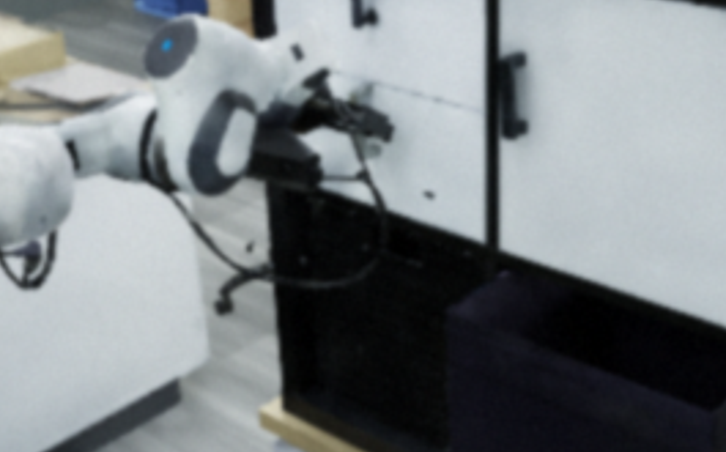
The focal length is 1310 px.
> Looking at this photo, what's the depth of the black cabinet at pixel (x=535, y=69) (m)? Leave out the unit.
1.41
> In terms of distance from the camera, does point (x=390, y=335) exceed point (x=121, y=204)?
No
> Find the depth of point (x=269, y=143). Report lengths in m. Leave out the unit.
1.43
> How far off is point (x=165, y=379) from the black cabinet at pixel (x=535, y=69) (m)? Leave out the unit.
2.20
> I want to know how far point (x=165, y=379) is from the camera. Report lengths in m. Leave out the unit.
3.42
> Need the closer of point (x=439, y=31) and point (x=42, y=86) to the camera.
point (x=439, y=31)
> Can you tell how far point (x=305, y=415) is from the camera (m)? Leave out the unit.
1.91
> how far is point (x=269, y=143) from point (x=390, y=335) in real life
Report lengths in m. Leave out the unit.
0.43
